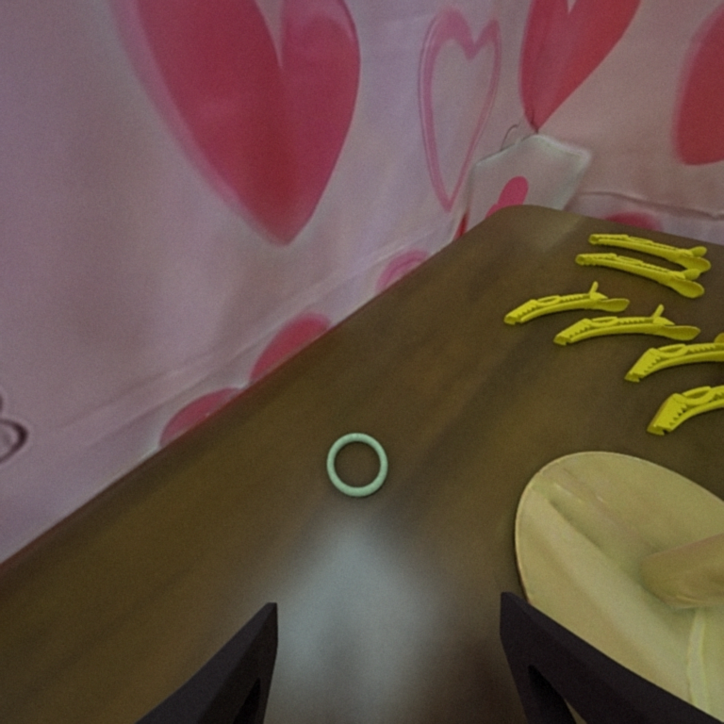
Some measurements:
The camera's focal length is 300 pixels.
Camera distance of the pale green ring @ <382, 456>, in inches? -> 8
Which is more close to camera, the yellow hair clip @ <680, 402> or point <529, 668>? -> point <529, 668>
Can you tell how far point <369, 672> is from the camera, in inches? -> 6
